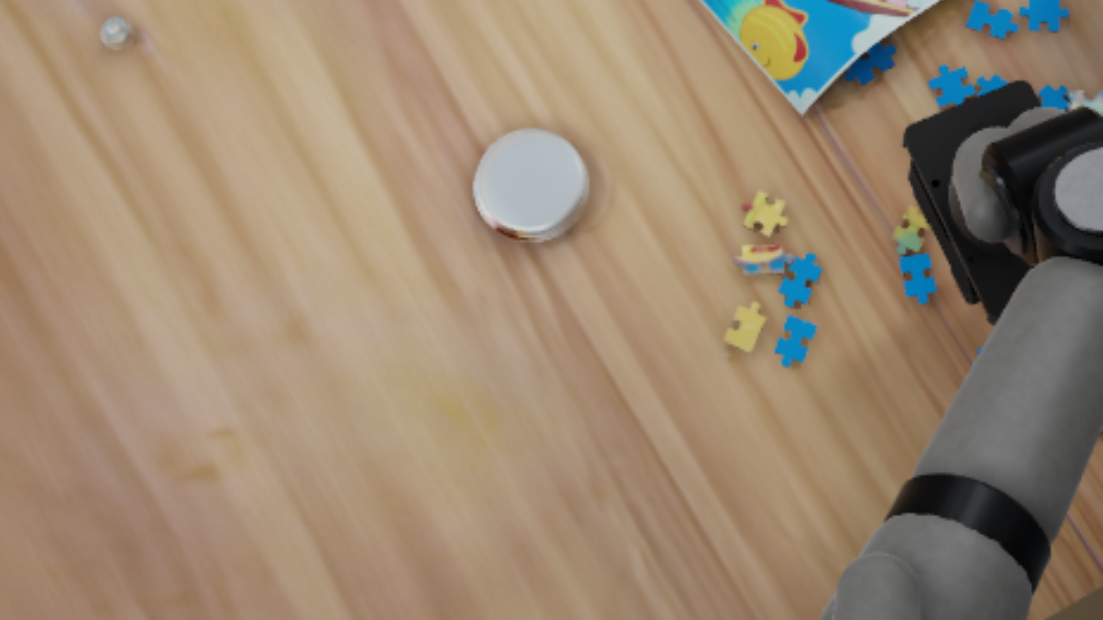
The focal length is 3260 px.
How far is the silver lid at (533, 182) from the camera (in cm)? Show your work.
True span: about 5.7 cm
Edges: (491, 225), (571, 145)
Span in the image = sqrt((571 - 491)^2 + (225 - 145)^2) = 113 px
Depth = focal length * true span / span in the image = 3260 * 5.7 / 113 = 164.4 cm
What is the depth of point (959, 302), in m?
1.607
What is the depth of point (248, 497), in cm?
160.0
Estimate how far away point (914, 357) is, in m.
1.601
